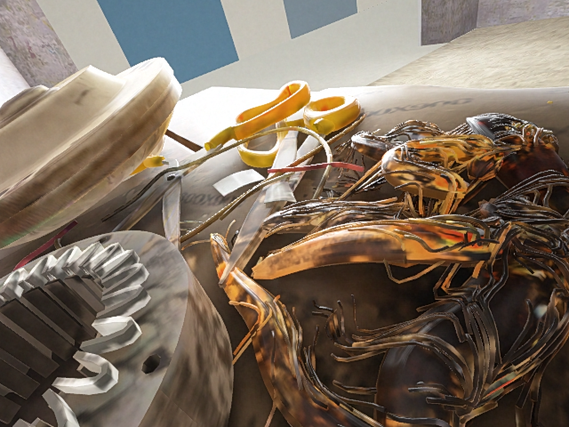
- What distance separates the open yellow handled scissors at (277, 111) from the camera?
- about 20.4 cm
- The cream fan motor casing at (36, 140) is less than 9 cm from camera, true? Answer yes or no.
- no
- Looking at this photo, is point (27, 334) or point (35, 202) farther from where the picture was taken?
- point (35, 202)
- How much distance lies between the open yellow handled scissors at (277, 111) and the cream fan motor casing at (36, 140), point to point?
- about 15.0 cm
- Give the depth of point (233, 357) relative to the camera.
- about 8.4 cm
- point (24, 347) or point (176, 204) nearer to camera
- point (24, 347)
- Estimate, in the real 3D scene, the distance from point (24, 347) to point (35, 202).
- about 8.5 cm
